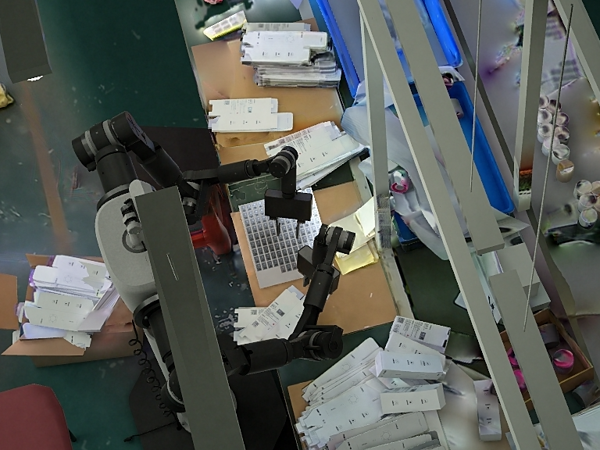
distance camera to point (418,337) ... 4.26 metres
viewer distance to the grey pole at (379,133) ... 3.84 metres
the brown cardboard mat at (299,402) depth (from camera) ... 4.25 metres
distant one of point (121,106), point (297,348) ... Point (121,106)
